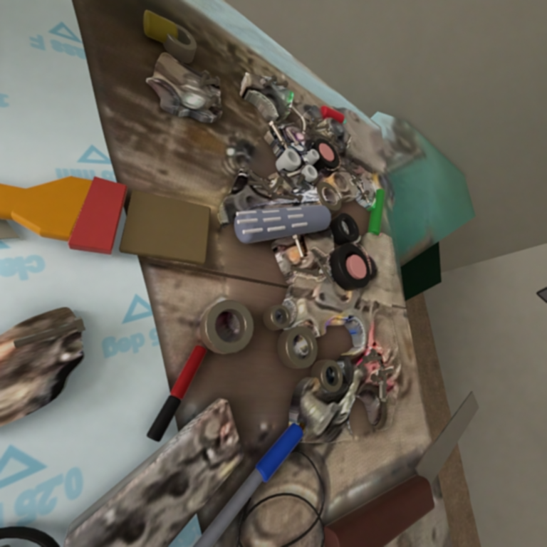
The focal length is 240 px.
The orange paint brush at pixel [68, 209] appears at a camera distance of 14.1 centimeters.
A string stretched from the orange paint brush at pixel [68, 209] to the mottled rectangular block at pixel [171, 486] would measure 16.5 centimeters.
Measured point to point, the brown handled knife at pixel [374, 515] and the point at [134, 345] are 22.4 centimeters apart.
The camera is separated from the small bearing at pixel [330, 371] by 21.8 centimeters.
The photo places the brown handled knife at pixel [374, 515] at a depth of 18.9 centimeters.
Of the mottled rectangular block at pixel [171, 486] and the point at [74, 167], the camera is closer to the mottled rectangular block at pixel [171, 486].
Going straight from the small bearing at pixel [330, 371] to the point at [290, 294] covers 7.8 centimeters.
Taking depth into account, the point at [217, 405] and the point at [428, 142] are 110.7 centimeters apart.
